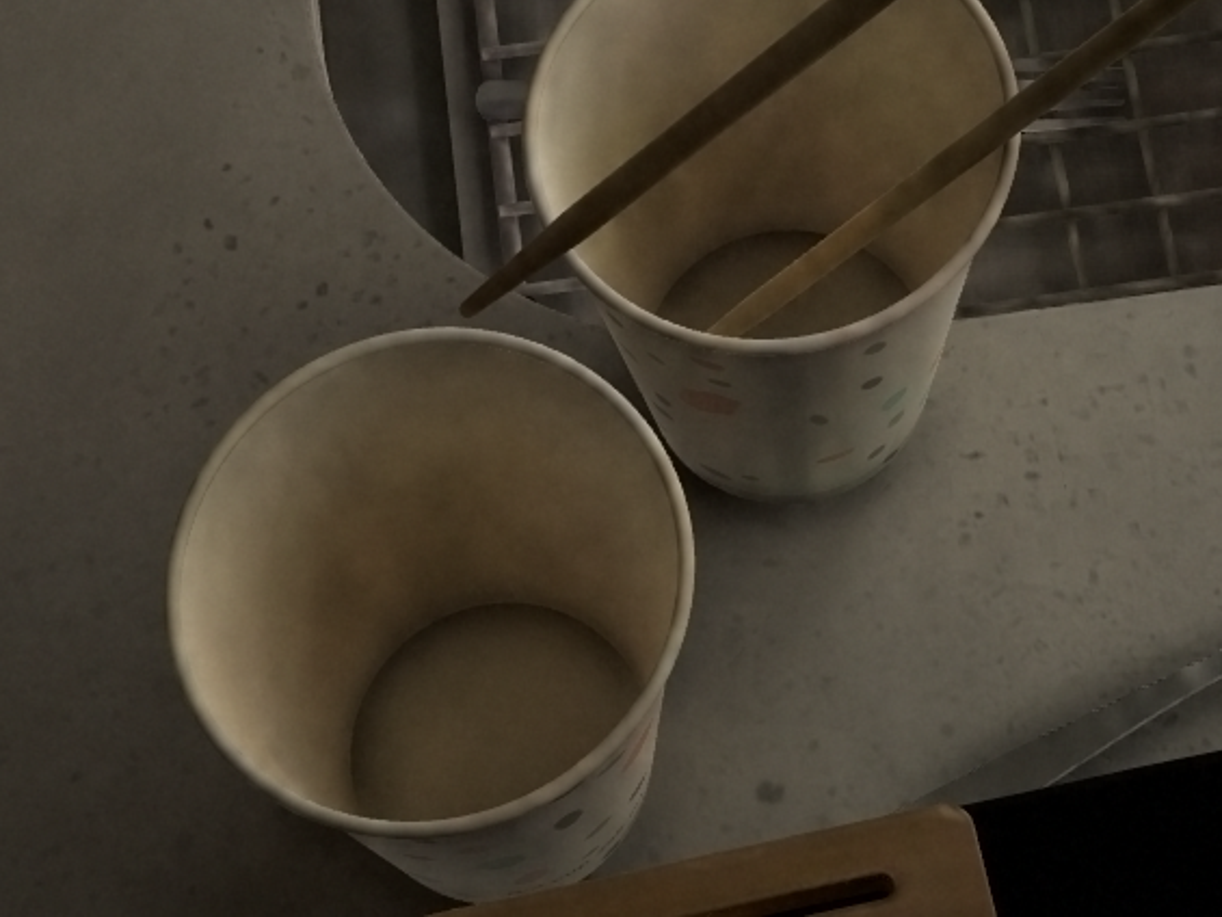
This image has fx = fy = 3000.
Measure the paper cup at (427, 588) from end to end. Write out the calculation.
Physical span ≈ 9.1 cm
Opposite edges: (365, 845), (490, 331)
Span in pixels = √((490 − 365)² + (845 − 331)²) = 529 px
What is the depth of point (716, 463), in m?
0.60
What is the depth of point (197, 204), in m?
0.65
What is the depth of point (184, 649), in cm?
49.2
